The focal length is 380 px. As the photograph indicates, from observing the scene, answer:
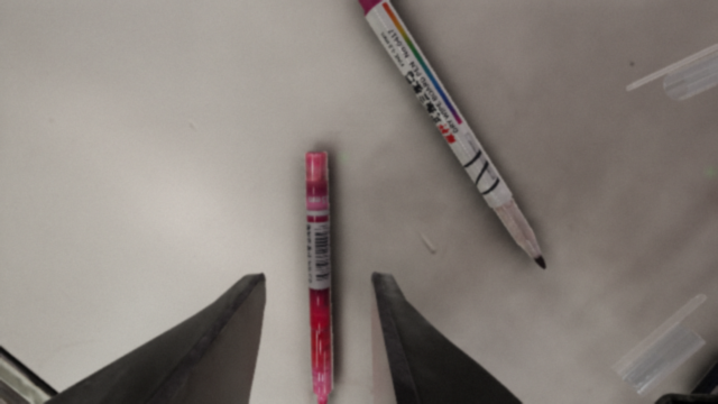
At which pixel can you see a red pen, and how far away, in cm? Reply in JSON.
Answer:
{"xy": [322, 359], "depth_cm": 17.2}

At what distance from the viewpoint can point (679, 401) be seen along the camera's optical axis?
0.134m

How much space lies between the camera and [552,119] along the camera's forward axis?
6.50 inches

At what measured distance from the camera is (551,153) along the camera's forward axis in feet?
0.549

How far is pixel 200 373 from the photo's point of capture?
8.3 centimetres

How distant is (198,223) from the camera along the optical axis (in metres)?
0.172

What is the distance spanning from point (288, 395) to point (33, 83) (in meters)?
0.180

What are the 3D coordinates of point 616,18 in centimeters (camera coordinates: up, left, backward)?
(7.6, -10.7, -15.9)

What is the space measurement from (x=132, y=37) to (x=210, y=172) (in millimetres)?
63

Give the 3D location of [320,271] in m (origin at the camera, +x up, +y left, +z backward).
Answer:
(-0.030, 0.017, -0.165)

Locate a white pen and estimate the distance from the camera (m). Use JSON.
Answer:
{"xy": [396, 43], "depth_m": 0.150}

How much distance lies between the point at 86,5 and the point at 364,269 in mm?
161

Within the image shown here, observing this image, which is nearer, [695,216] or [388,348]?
[388,348]

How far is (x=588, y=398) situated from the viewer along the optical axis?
186mm

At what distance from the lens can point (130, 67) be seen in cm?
16.2

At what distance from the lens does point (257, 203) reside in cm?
17.1

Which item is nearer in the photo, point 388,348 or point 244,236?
point 388,348

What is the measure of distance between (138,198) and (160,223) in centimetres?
1.5

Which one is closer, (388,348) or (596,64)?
(388,348)
